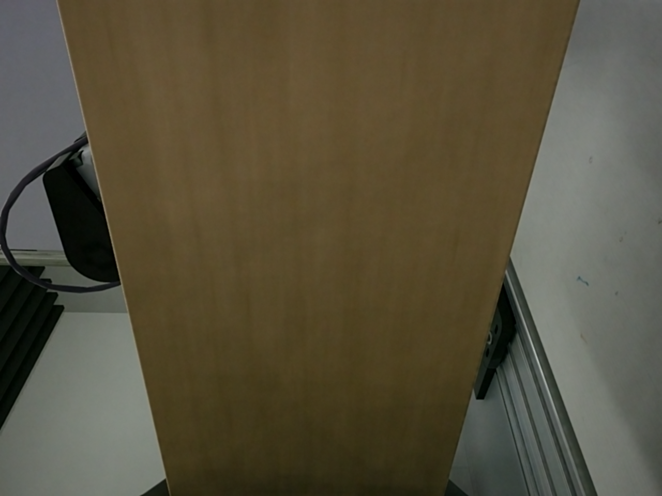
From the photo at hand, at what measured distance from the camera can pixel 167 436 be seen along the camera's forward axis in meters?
0.087

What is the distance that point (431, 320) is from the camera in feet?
0.229

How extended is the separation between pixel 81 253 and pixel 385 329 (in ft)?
1.567

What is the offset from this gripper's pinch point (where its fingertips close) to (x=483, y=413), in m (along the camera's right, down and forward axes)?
(0.165, 0.121, 0.409)

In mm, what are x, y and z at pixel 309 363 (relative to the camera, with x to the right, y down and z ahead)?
(-3, 17, 76)

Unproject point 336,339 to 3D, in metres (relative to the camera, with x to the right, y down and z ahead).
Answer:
(0.001, 0.013, 0.073)

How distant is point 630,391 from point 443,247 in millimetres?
288

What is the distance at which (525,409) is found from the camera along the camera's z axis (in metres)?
0.436

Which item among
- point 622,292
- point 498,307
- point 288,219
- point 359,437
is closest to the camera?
point 288,219

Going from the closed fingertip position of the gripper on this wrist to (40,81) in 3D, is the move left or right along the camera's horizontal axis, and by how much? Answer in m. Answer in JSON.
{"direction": "left", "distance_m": 0.413}

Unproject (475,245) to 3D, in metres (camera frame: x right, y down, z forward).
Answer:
(0.017, 0.000, 0.063)

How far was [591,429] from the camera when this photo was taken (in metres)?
0.335

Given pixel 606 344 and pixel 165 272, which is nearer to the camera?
pixel 165 272

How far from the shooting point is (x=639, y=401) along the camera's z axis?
0.931 ft

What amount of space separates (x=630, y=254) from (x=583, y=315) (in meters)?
0.068

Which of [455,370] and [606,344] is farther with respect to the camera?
[606,344]

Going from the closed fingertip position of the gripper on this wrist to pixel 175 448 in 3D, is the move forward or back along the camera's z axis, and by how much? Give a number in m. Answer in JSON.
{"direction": "back", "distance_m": 0.049}

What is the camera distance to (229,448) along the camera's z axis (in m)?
0.088

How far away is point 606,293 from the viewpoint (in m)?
0.320

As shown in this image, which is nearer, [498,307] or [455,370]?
[455,370]

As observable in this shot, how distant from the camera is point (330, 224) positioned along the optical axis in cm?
6.2

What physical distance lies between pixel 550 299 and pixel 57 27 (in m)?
0.693

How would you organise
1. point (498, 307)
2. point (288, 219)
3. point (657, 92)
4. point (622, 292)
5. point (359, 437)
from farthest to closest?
1. point (498, 307)
2. point (622, 292)
3. point (657, 92)
4. point (359, 437)
5. point (288, 219)

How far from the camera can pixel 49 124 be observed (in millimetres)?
799

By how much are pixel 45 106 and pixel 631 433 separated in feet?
2.719

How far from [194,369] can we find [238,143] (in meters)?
0.038

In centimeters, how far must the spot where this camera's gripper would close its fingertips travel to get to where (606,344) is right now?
24.9
